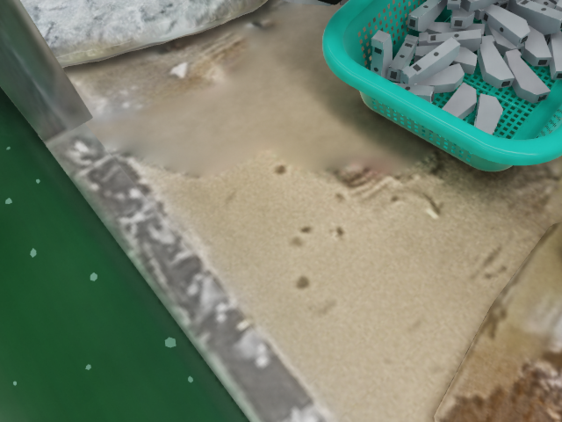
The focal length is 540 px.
What's the 3D distance point (543, 17) to point (187, 311) (m)? Return JSON.
Answer:
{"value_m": 0.300}
Could you work out the distance between point (66, 336) and point (73, 258) (m)? Return JSON.
Answer:
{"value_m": 0.049}
Tell me how far into the scene point (118, 312) sits, measured from the camera. I need it in m. Return JSON.
Answer:
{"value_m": 0.318}
Which one is less deep in the scene, point (543, 17) or point (187, 311)? Return JSON.
Answer:
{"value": "point (187, 311)"}
What distance is point (66, 336) from the camera at (m)? Return JSON.
Answer:
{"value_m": 0.313}
Compute the depth of point (525, 381) in camera coordinates. I need it in m. Return JSON.
Answer:
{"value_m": 0.265}
